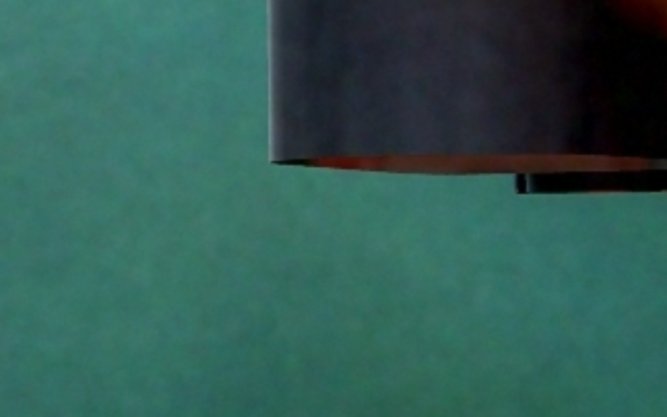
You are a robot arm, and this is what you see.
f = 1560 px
For this image, determine the depth of the spot at [302, 387]. Give it in millimeters.

188mm.

Is the spot at [395, 360] nearer to the camera than the spot at [234, 7], or the other way round?

The spot at [395, 360].

Tell me the distance from the viewpoint to the spot at [599, 347]. Give it in millimeters.

200mm.

What's the depth of the spot at [312, 292] in this frame, in millimeters?

198mm.

What distance is the spot at [100, 300] from the camera at, in millimeters?

191mm.

